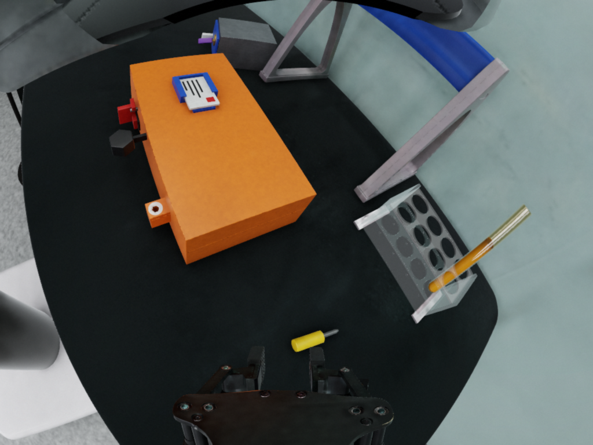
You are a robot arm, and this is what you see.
Q: Which of the white rectangular card at (x=200, y=94) and the case at (x=204, y=196) is the camera farther from?
A: The white rectangular card
Q: The case at (x=204, y=196) from the clear test tube rack at (x=420, y=273), distance (centimetres)?
A: 31 centimeters
Q: Which of the two, the clear test tube rack at (x=420, y=273) or the spot at (x=117, y=148), is further from the camera?
A: The clear test tube rack at (x=420, y=273)
Q: Work out how far the spot at (x=187, y=433) is from the camera's viewpoint. I need it in centimetres.
A: 9 centimeters
Q: Depth-wise, which is further back, the spot at (x=460, y=397) or the spot at (x=351, y=219)?
A: The spot at (x=460, y=397)
